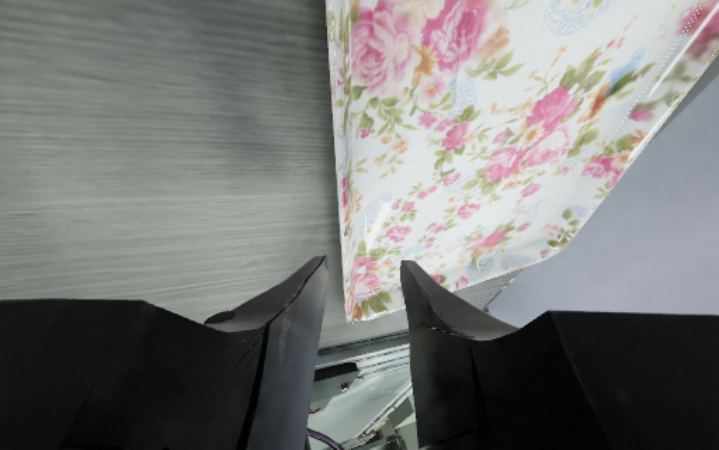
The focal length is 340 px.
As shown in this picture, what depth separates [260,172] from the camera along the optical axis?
0.527ft

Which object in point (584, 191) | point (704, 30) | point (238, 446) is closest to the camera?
point (238, 446)

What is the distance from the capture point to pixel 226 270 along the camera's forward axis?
0.205 m

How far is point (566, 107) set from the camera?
0.646ft

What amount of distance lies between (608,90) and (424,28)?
13.6cm

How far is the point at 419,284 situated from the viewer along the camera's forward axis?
11.0 cm

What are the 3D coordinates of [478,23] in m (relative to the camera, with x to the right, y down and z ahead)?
(0.048, -0.082, 0.139)

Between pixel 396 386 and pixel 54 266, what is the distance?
52.0 cm

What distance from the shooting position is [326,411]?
20.87 inches

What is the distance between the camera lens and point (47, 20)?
0.319 ft

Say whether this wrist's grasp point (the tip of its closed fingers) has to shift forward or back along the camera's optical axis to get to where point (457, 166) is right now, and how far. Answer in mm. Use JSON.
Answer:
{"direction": "forward", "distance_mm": 58}

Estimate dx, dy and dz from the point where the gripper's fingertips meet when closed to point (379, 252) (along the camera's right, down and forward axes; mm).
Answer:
(12, 5, 99)

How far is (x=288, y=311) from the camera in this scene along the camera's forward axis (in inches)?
3.50

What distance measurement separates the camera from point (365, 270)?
0.254m

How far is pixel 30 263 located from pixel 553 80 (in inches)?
10.53

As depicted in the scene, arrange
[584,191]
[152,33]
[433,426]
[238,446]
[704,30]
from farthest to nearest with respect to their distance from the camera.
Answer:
[584,191] → [704,30] → [152,33] → [433,426] → [238,446]

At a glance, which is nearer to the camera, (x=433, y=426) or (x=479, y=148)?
(x=433, y=426)

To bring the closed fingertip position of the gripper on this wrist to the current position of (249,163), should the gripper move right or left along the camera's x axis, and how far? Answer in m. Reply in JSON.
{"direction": "left", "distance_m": 0.052}

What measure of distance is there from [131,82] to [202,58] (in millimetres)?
25

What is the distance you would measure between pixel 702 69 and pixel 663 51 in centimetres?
2.3

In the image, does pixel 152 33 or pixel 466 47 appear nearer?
pixel 152 33

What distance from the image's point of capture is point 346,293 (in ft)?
0.769

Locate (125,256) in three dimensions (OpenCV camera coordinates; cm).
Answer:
(-11.6, 1.6, 17.0)

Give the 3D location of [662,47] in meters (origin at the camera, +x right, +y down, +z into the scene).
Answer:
(0.166, -0.098, 0.187)

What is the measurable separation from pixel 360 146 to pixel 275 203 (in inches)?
2.09

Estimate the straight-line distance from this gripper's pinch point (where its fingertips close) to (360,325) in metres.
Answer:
0.209
